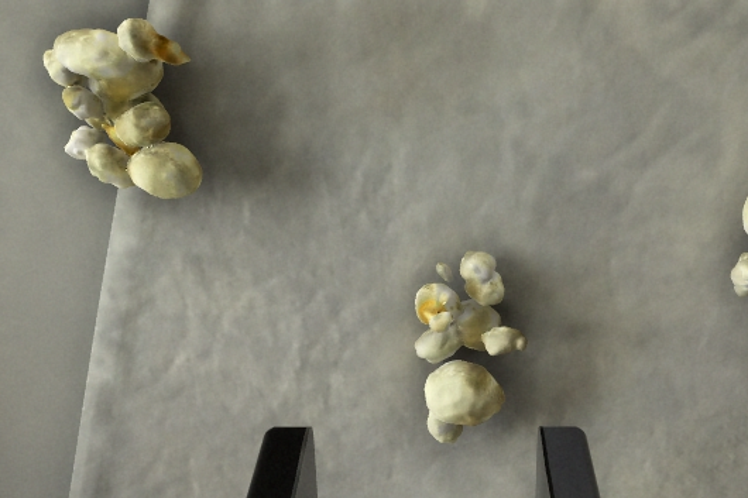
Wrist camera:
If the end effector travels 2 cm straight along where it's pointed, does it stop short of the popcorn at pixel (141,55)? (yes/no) Yes.
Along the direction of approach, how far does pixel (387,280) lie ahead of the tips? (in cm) 5.8 cm.
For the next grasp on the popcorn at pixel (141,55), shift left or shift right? Left.
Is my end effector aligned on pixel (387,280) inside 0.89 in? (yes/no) Yes.
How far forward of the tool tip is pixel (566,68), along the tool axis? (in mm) 57 mm.
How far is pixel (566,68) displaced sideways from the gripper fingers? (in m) Right 0.025 m.
